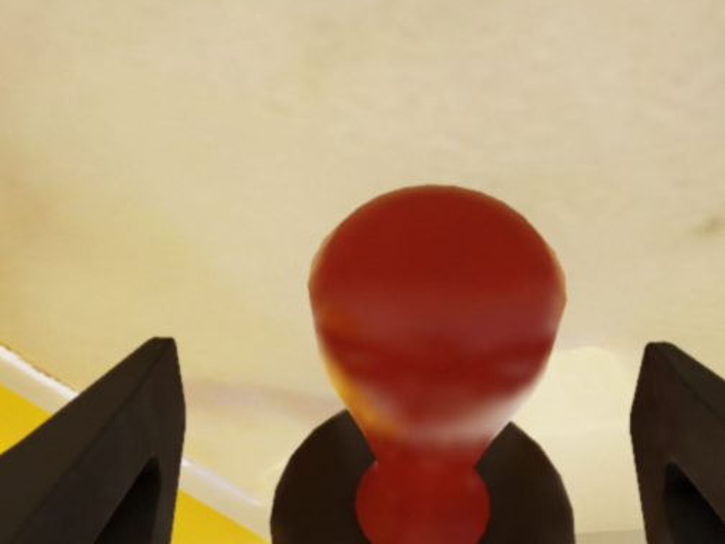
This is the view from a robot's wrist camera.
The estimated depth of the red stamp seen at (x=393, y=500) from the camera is 123 millimeters.
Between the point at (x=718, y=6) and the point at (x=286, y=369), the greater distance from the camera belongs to the point at (x=286, y=369).
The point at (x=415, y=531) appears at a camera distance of 125 millimeters.
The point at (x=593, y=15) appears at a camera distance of 84 millimeters.
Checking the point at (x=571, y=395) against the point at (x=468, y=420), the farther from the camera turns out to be the point at (x=571, y=395).
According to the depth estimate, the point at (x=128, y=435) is 95 millimeters from the camera.
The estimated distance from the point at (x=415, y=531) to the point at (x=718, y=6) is 76 millimeters.
